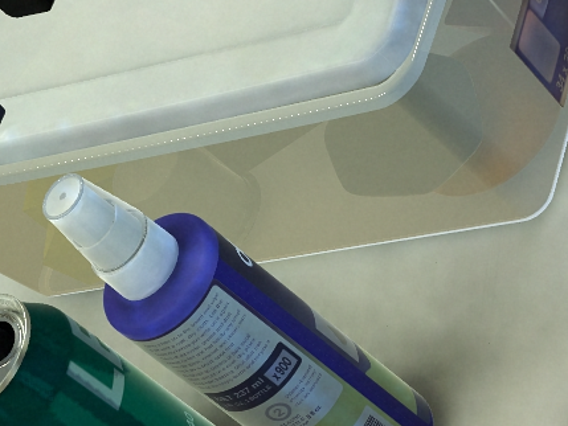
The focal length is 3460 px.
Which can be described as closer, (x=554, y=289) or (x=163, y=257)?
(x=163, y=257)

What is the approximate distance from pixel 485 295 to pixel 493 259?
0.053ft

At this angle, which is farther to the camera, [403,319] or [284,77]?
[403,319]

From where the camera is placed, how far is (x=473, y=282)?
1342mm

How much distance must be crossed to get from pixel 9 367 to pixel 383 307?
159 millimetres

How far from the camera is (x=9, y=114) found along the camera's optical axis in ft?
4.45

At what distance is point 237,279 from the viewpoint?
48.61 inches

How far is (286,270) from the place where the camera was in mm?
1419

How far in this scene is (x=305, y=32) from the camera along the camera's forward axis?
126.7 centimetres

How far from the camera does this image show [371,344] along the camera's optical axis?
1.36 m

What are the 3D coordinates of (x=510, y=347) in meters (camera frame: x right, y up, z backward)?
(0.085, -0.051, -1.309)

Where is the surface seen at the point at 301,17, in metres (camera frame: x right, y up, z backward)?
(0.006, 0.072, -1.278)

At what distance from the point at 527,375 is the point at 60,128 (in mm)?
203

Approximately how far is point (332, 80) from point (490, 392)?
0.14 metres

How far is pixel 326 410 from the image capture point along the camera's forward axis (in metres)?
1.27

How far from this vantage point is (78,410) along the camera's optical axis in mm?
1307
